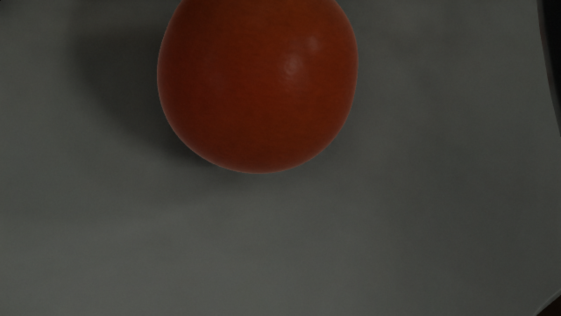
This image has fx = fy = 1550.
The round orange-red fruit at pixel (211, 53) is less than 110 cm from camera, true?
yes
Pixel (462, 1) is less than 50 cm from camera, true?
no
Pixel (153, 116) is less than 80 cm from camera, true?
yes
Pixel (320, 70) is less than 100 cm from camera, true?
yes
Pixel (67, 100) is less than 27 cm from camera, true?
no
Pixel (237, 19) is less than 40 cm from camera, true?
no
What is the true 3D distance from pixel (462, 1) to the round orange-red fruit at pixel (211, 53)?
13.5 cm
